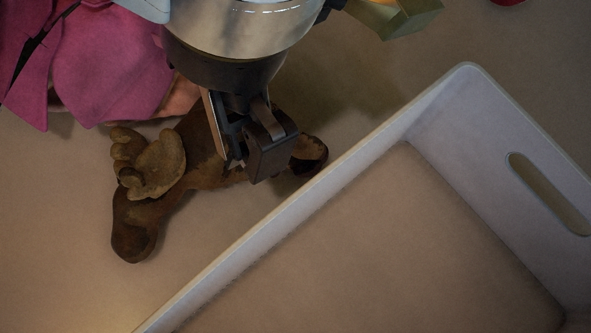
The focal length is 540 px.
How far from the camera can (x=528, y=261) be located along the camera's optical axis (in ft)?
1.860

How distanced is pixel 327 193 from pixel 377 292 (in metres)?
0.123

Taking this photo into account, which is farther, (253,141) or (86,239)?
(86,239)

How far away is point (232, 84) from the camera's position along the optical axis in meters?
0.291

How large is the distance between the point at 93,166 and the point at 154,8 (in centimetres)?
34.7

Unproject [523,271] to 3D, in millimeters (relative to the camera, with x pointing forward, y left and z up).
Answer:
(578, -246, -113)

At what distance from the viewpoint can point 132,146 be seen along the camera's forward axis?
1.676 feet

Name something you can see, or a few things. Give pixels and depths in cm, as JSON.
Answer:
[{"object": "brown plush toy", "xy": [142, 168], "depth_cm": 46.3}]

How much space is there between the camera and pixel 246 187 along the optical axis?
1.828 feet

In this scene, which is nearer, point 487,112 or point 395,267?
point 487,112

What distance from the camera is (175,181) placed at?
46.8 centimetres

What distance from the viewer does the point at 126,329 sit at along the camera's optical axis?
0.496 metres

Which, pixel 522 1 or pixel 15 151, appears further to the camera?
pixel 522 1

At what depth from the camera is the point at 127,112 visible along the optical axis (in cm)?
50.2

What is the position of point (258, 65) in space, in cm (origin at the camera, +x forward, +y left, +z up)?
(27.7, 1.9, 5.2)

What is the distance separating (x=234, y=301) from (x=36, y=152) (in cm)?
24.5

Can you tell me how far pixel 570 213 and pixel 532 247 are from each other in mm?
101

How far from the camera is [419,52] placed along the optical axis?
0.645m
